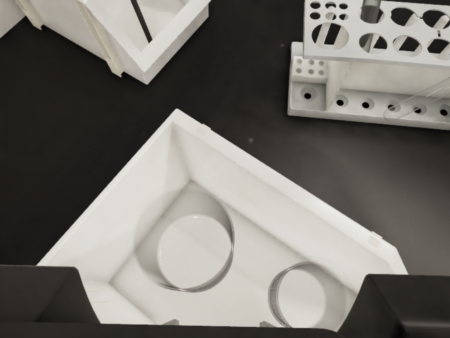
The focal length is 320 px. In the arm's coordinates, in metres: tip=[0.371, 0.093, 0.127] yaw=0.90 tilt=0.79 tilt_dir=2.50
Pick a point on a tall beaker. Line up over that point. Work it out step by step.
Tall beaker: at (188, 222)
Spot straight below the gripper: (224, 314)
Offset right in the image ~ -0.036 m
Offset up in the image ~ 0.080 m
Image right, in the arm's axes = (cos(yaw), sin(yaw)) = (cos(0.90), sin(0.90)) = (0.622, 0.783)
Image up, in the arm's axes = (-sin(yaw), cos(yaw)) = (-0.783, 0.622)
Move = offset right * image right + offset up * image up = -0.036 * (0.622, 0.783) + 0.080 * (-0.783, 0.622) = (-0.085, 0.022) m
New position = tip + move = (0.371, 0.093) + (-0.085, 0.022) = (0.286, 0.115) m
Length of the move = sqrt((-0.085)**2 + 0.022**2) = 0.088 m
Lined up before the move (within 0.02 m)? 0.088 >= 0.02, so no
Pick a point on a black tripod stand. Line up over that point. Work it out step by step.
Black tripod stand: at (140, 18)
Spot straight below the gripper: (224, 314)
Offset right in the image ~ -0.095 m
Offset up in the image ~ 0.286 m
Image right, in the arm's axes = (cos(yaw), sin(yaw)) = (cos(0.90), sin(0.90)) = (0.622, 0.783)
Image up, in the arm's axes = (-sin(yaw), cos(yaw)) = (-0.783, 0.622)
Move = offset right * image right + offset up * image up = -0.095 * (0.622, 0.783) + 0.286 * (-0.783, 0.622) = (-0.283, 0.104) m
New position = tip + move = (0.371, 0.093) + (-0.283, 0.104) = (0.088, 0.197) m
Length of the move = sqrt((-0.283)**2 + 0.104**2) = 0.302 m
Lined up before the move (within 0.02 m)? 0.302 >= 0.02, so no
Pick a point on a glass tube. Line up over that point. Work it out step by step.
Glass tube: at (415, 101)
Spot straight below the gripper: (224, 314)
Offset right in the image ~ 0.181 m
Offset up in the image ~ 0.193 m
Image right, in the arm's axes = (cos(yaw), sin(yaw)) = (cos(0.90), sin(0.90)) = (0.622, 0.783)
Image up, in the arm's axes = (-sin(yaw), cos(yaw)) = (-0.783, 0.622)
Move = offset right * image right + offset up * image up = 0.181 * (0.622, 0.783) + 0.193 * (-0.783, 0.622) = (-0.039, 0.262) m
New position = tip + move = (0.371, 0.093) + (-0.039, 0.262) = (0.332, 0.355) m
Length of the move = sqrt((-0.039)**2 + 0.262**2) = 0.265 m
Lined up before the move (within 0.02 m)? 0.265 >= 0.02, so no
